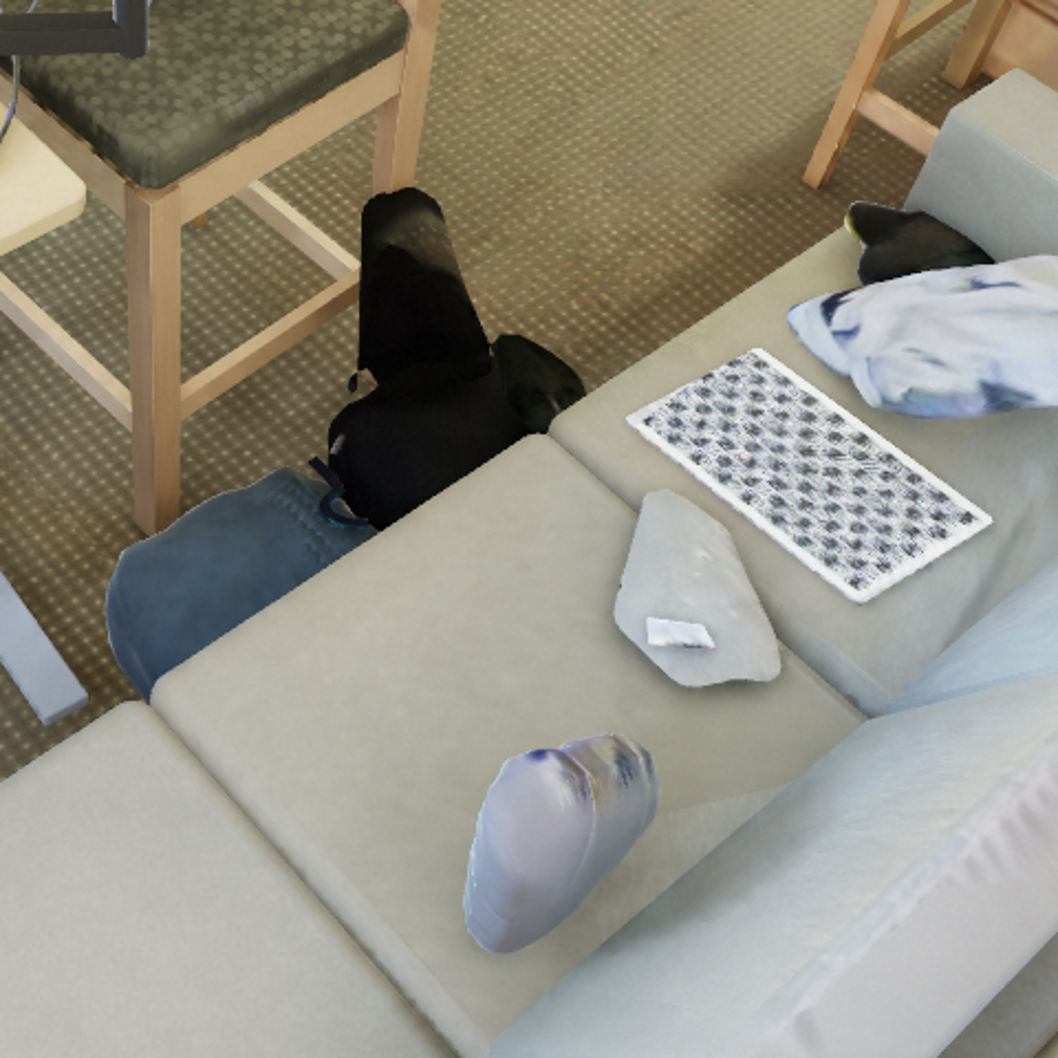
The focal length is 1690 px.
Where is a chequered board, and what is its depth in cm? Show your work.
Position in the image: (792, 488)
Edge pixels: (688, 384), (927, 563)
Span in the image = sqrt((927 - 688)^2 + (563 - 384)^2) = 299 px
Actual span: about 33.7 cm
Depth = focal length * actual span / span in the image = 1690 * 33.7 / 299 = 190.5 cm
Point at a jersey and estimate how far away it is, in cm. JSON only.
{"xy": [913, 349], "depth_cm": 192.0}
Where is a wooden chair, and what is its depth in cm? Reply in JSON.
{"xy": [851, 104], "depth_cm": 274.1}
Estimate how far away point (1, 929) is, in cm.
154.6
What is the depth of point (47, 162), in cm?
157.6
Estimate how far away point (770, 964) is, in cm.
125.1
